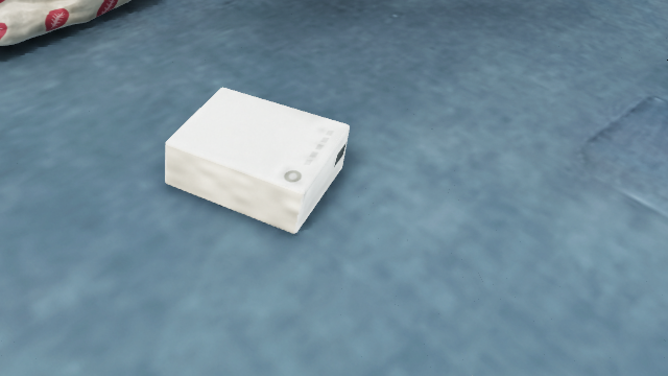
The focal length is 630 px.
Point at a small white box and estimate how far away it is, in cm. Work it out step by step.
Position in the image: (247, 161)
Edge pixels: (181, 125), (330, 183)
Apparent size = √((330 − 181)² + (183 − 125)²) = 160 px
Physical size ≈ 7.4 cm
Depth = focal length × physical size ÷ apparent size = 630 × 7.4 ÷ 160 = 29.1 cm
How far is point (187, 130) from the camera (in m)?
0.294
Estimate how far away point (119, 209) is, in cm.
28.9
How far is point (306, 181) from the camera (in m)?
0.271
